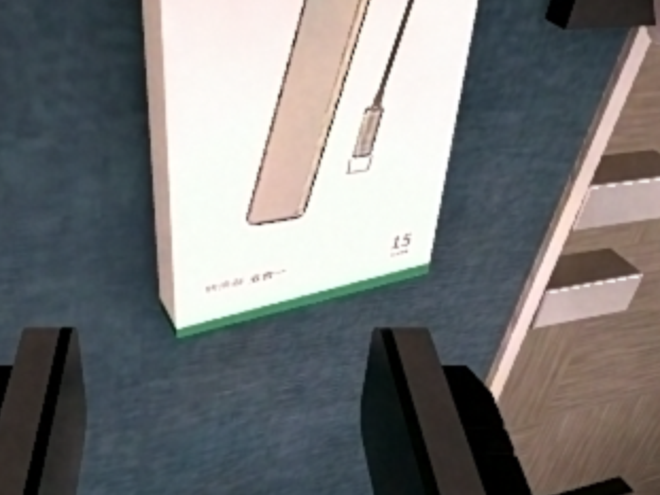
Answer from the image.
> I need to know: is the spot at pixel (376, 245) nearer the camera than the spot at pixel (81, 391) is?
No
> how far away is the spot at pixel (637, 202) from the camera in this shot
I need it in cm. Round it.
Approx. 50 cm
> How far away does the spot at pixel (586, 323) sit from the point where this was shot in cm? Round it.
Approx. 193 cm
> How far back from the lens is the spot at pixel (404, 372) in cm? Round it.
Approx. 11 cm
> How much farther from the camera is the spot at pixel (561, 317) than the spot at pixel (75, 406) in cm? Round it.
Approx. 42 cm
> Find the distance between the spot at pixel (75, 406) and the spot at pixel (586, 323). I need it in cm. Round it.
Approx. 191 cm
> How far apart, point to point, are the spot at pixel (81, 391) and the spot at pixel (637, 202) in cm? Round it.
Approx. 44 cm
